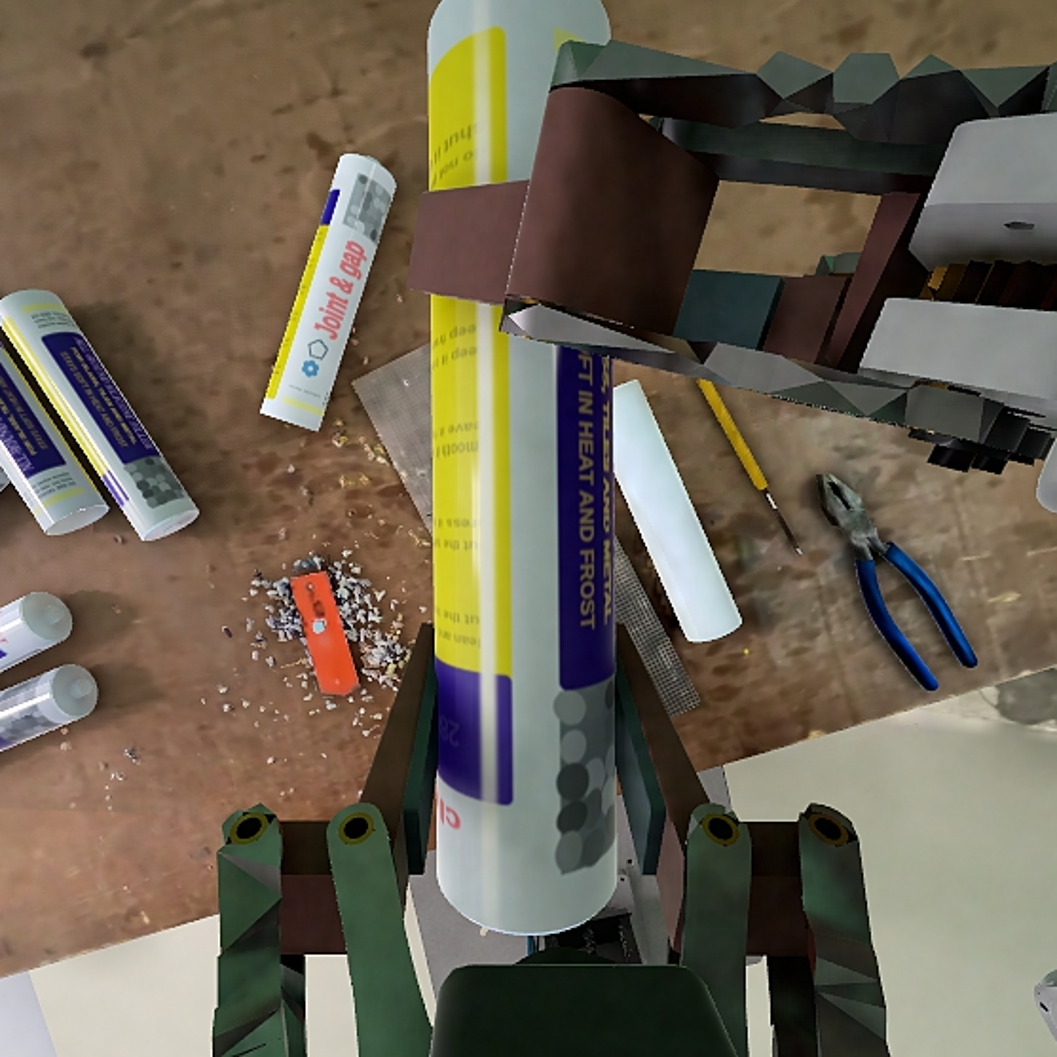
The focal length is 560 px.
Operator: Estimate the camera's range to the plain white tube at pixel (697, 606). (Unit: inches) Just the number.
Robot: 17.5
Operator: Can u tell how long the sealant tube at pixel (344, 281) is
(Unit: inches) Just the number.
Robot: 8.6
